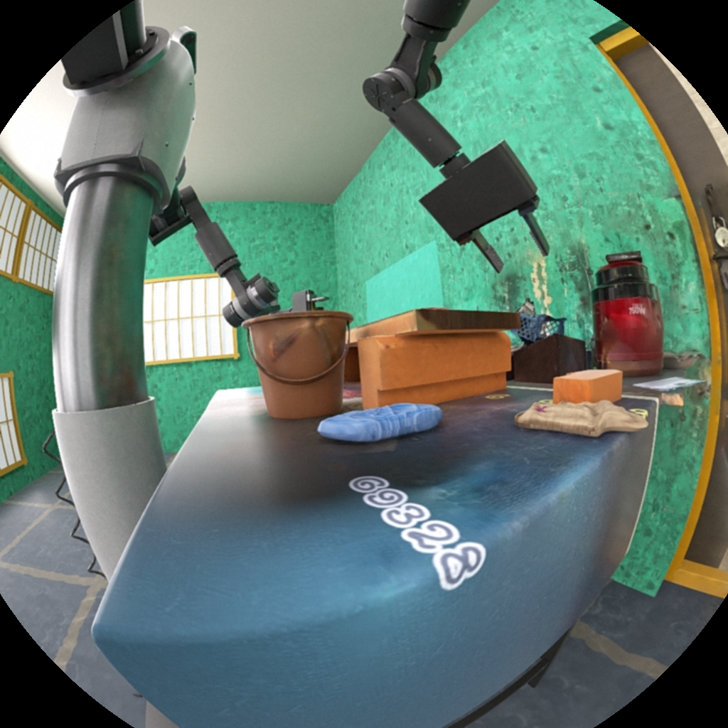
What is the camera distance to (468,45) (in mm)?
906

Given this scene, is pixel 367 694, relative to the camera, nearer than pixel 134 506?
Yes

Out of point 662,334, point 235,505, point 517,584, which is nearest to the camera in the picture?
point 517,584

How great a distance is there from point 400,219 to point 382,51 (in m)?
1.259

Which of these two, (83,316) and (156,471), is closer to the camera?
(83,316)

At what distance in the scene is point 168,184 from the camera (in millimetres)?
356

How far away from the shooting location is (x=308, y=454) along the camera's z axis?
0.817ft

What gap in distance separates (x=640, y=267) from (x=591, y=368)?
0.331m

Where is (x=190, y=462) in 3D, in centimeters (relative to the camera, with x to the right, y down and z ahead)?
(-15.6, 8.9, 22.6)

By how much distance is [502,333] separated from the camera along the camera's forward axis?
0.494 metres

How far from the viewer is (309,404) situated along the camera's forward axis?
40.0 centimetres

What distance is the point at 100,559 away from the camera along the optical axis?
245 millimetres

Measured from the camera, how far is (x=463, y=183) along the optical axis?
0.299m

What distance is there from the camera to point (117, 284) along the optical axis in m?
0.293

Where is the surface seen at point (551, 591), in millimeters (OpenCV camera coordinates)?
(136, 165, 139)

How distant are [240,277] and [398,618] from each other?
83.6 centimetres

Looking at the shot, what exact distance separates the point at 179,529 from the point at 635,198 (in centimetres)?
121.2
